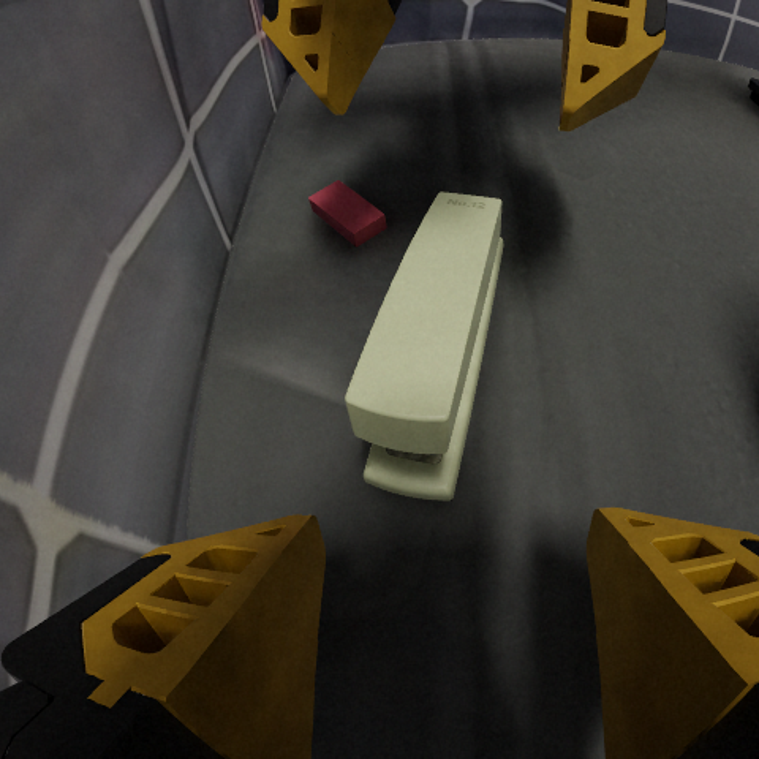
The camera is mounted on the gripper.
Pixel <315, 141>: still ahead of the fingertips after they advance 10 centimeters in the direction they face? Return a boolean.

True

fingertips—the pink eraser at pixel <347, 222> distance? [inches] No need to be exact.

Around 6 inches.

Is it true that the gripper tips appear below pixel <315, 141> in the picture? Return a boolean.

True.

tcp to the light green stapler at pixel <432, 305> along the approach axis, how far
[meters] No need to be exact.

Around 0.05 meters.

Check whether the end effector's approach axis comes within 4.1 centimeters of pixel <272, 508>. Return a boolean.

False

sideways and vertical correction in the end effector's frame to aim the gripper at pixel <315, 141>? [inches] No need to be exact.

3 inches to the left; 4 inches up.

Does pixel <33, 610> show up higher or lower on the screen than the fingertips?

Lower.

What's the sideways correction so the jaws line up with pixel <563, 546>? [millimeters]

38 millimeters to the right.

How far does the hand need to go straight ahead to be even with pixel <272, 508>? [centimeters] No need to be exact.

Around 4 centimeters.

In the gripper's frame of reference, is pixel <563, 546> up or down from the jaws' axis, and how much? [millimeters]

39 millimeters down.

